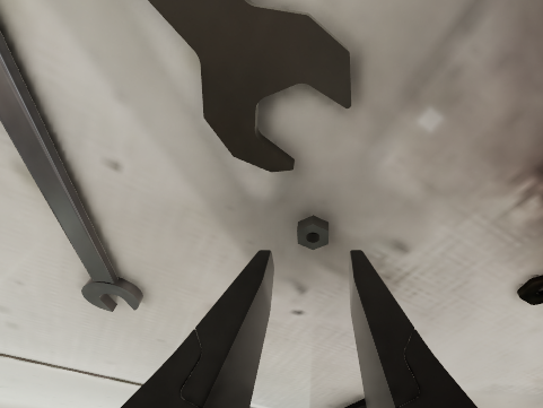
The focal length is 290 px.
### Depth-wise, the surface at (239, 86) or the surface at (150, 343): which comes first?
The nearer one is the surface at (239, 86).

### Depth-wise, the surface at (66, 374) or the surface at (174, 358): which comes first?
The nearer one is the surface at (174, 358).

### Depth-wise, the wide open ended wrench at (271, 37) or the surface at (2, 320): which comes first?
The nearer one is the wide open ended wrench at (271, 37).

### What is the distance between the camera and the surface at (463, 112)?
About 7.6 centimetres from the camera.

